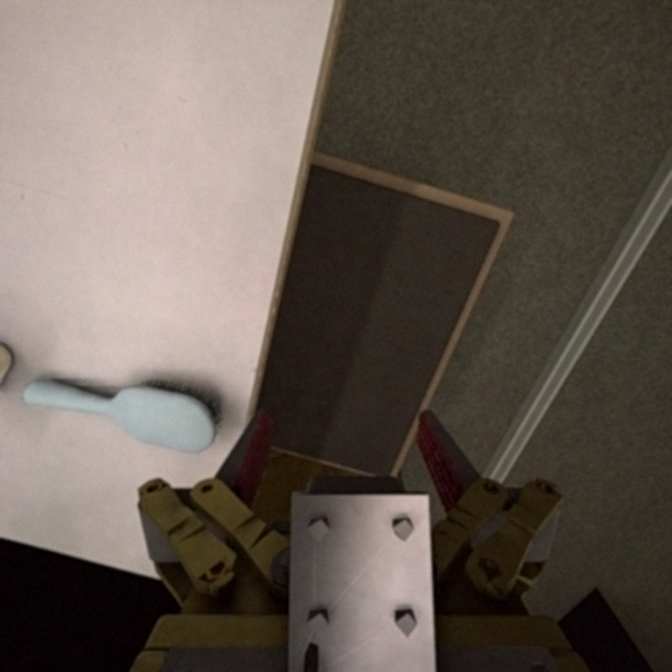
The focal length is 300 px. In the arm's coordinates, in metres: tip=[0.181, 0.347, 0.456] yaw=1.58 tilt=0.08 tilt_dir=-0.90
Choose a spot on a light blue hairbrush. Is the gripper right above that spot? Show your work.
Light blue hairbrush: pixel (140, 408)
Where the gripper would land: (352, 296)
Gap right in the image ≈ -0.213 m
Gap up in the image ≈ -0.064 m
Image right, in the arm's axes = (cos(yaw), sin(yaw)) = (cos(1.58), sin(1.58)) = (-0.009, 1.000)
Image up, in the arm's axes = (-sin(yaw), cos(yaw)) = (-1.000, -0.009)
Move = gap right · image right + gap up · image up = -0.213 · (-0.009, 1.000) + (-0.064) · (-1.000, -0.009) = (0.066, -0.212) m
New position = tip + move = (0.181, 0.347) + (0.066, -0.212) = (0.247, 0.135) m
Length of the move = √(0.066² + (-0.212)²) = 0.222 m
Lined up (within 0.02 m)? 0.222 ≥ 0.02, so no
